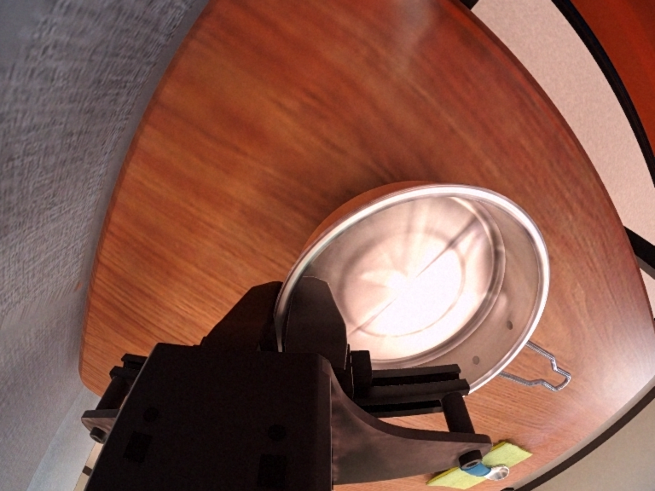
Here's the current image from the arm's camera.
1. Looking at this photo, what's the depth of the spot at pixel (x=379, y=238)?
approximately 11.0 centimetres
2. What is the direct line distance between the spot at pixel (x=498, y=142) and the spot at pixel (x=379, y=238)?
approximately 7.6 centimetres
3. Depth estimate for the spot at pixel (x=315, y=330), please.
approximately 7.8 centimetres
